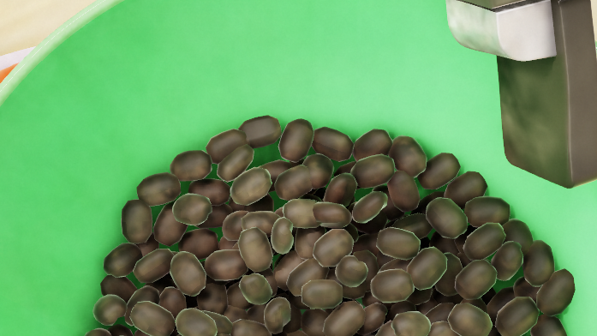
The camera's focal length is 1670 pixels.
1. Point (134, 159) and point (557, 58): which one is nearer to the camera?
Point (557, 58).
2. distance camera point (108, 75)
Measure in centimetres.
36.4 centimetres.
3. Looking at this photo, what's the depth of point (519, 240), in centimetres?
37.3 centimetres.
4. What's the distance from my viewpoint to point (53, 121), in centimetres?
36.0 centimetres.
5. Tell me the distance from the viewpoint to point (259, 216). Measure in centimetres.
38.0 centimetres.
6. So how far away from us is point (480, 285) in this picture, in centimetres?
37.2 centimetres.
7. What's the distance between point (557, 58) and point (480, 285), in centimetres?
8.5 centimetres.
